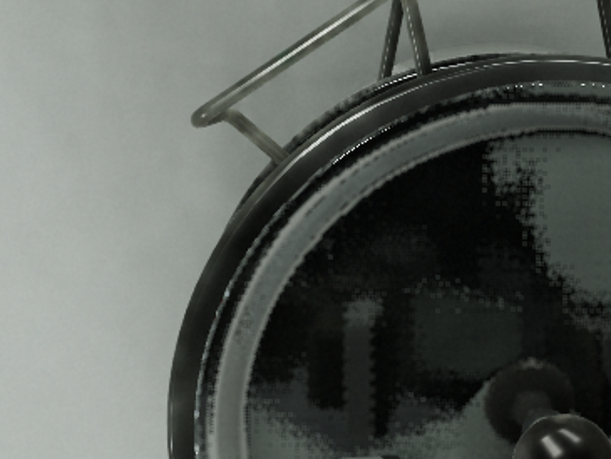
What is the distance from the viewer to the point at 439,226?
19.0 centimetres

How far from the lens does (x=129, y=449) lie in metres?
0.301

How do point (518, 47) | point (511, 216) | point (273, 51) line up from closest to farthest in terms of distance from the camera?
point (511, 216)
point (518, 47)
point (273, 51)

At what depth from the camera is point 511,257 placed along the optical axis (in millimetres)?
190

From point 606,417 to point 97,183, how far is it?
131mm

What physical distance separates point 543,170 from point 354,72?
0.317 feet

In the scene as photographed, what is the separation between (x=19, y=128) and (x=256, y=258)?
0.117 m

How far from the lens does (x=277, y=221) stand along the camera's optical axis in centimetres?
18.6

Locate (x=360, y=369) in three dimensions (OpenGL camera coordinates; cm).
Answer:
(0.7, -1.9, -19.3)

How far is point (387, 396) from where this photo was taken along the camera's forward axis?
0.194 m

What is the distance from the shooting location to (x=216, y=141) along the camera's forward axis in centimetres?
28.6

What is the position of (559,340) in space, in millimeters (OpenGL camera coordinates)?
(34, -15, -192)

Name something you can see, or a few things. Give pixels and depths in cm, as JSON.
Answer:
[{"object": "metal container", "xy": [409, 96], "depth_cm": 18.5}]

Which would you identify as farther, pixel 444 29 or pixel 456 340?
pixel 444 29

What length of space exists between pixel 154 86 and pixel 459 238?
111 millimetres

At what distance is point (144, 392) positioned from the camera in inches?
11.74

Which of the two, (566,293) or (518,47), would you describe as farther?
(518,47)

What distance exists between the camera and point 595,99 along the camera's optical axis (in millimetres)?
184
